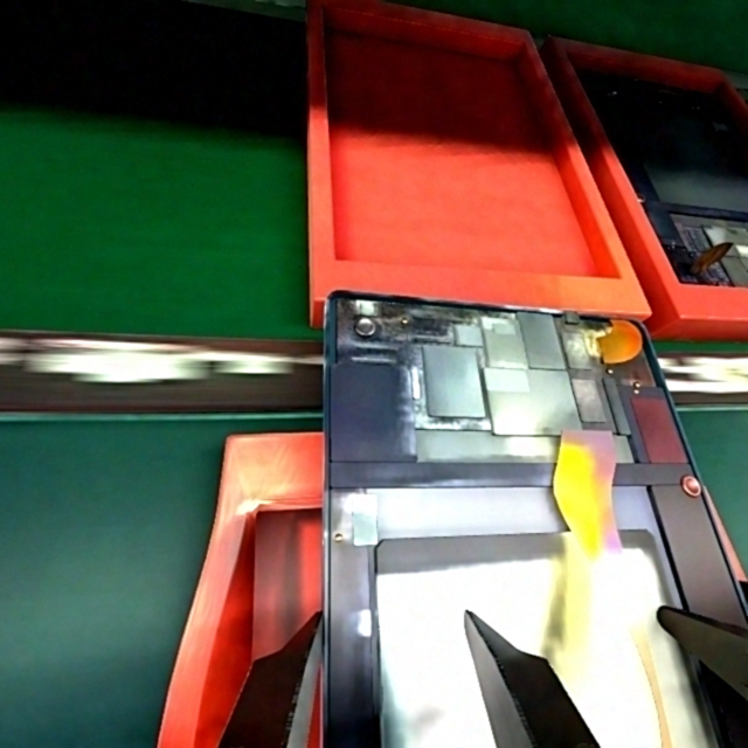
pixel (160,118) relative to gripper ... 15.8 cm to the left / 26.3 cm up / 15.1 cm forward
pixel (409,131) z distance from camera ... 31.0 cm
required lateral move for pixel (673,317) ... right
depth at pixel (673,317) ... 26.2 cm
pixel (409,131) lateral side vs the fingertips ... right
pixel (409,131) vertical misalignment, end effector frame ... 26.8 cm up
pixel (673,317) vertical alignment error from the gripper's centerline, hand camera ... 11.8 cm up
